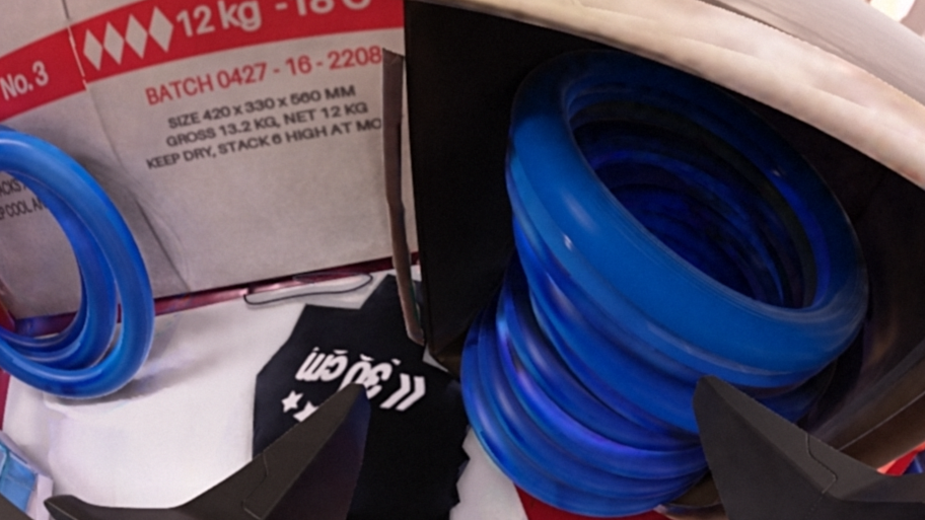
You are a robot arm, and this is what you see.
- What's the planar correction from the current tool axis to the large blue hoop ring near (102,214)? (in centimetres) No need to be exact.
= left: 34 / down: 1
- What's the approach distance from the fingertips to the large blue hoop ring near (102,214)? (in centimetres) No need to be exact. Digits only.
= 17
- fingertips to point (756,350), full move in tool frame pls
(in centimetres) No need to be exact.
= right: 11 / down: 4 / forward: 6
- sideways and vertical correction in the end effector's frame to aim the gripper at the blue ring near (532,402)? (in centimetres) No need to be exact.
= right: 2 / down: 18
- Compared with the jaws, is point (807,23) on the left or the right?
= right
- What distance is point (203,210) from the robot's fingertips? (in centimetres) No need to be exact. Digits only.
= 42
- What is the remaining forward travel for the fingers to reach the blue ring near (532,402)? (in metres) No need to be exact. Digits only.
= 0.19
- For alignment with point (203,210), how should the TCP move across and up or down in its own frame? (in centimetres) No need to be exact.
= left: 31 / down: 4
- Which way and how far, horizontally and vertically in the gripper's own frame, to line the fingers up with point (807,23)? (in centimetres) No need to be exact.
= right: 12 / up: 11
